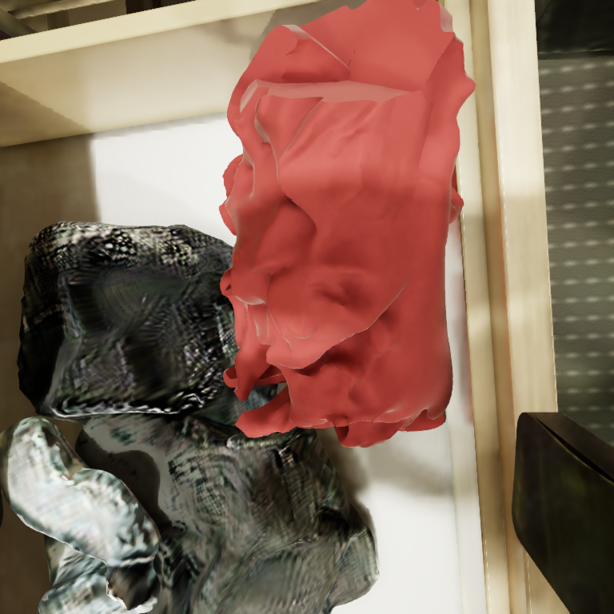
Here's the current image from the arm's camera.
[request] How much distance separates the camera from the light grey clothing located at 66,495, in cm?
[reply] about 27.8 cm
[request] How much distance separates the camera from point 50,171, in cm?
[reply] about 42.8 cm
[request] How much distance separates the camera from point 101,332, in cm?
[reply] about 33.5 cm
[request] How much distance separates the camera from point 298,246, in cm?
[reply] about 19.7 cm
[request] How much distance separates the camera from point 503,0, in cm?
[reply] about 19.8 cm
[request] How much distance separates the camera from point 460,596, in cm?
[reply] about 40.4 cm
